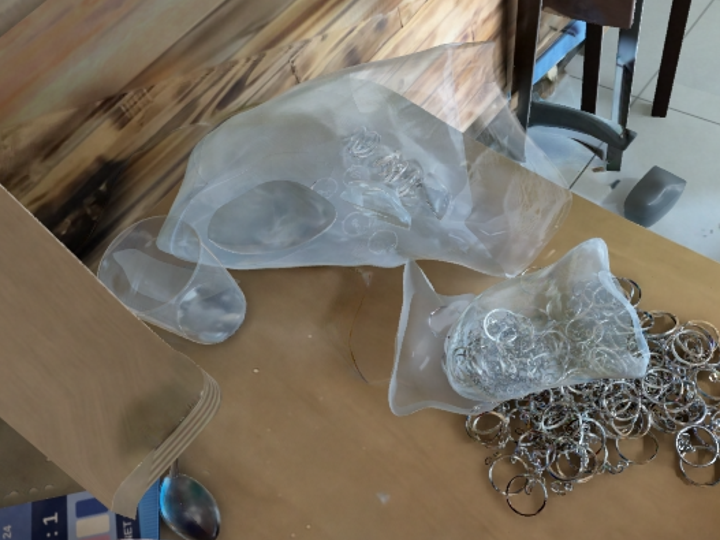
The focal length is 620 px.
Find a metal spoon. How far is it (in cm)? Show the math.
Position in the image: (187, 496)
Opposite edges: (167, 524), (206, 489)
Span in the image = √((206 − 167)² + (524 − 489)²) = 52 px
Real span ≈ 3.3 cm
Distance = focal length × real span / span in the image = 620 × 3.3 / 52 = 39.3 cm
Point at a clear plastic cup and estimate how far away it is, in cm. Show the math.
Position in the image: (183, 304)
Opposite edges: (124, 230), (230, 336)
Span in the image = √((230 − 124)² + (336 − 230)²) = 150 px
Real span ≈ 10.9 cm
Distance = focal length × real span / span in the image = 620 × 10.9 / 150 = 45.1 cm
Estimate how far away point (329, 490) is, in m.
0.405
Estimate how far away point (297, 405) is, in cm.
44.0
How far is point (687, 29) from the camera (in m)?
1.570
